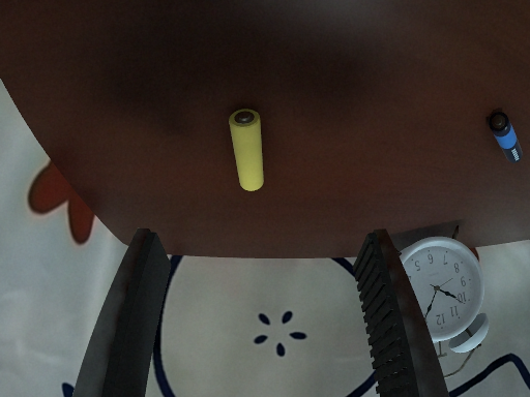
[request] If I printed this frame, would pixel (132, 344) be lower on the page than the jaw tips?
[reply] yes
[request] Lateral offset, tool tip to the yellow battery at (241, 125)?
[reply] 0.9 cm to the left
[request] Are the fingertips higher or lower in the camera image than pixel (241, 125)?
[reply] lower
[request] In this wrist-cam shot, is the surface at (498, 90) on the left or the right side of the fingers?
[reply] right
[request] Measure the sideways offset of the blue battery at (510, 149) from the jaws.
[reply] 15.6 cm to the right
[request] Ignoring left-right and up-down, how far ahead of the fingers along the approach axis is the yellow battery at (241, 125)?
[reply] approximately 3.9 cm
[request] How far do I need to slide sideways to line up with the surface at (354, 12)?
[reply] 3.5 cm to the right
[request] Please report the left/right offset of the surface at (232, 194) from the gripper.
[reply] 2.1 cm to the left
